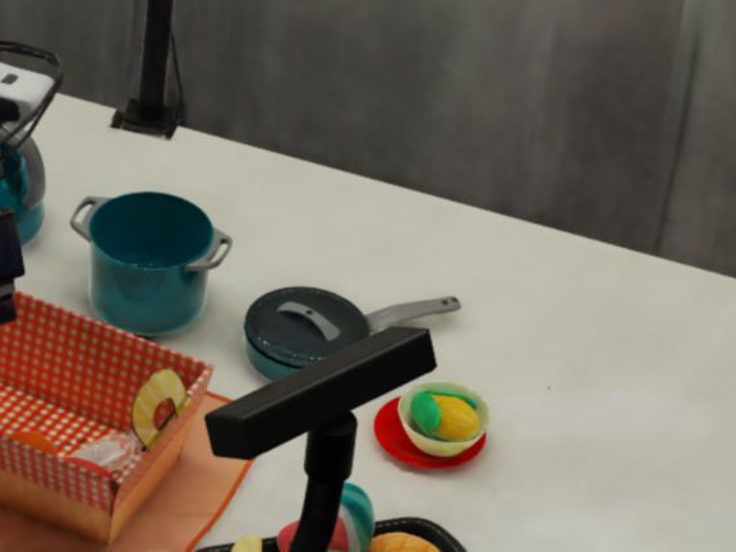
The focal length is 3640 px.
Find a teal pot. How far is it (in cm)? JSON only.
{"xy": [146, 271], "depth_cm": 324.3}
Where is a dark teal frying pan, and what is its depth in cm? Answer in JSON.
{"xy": [399, 317], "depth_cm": 331.0}
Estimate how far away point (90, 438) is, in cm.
316.7
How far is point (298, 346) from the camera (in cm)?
324.4
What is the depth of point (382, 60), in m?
3.55
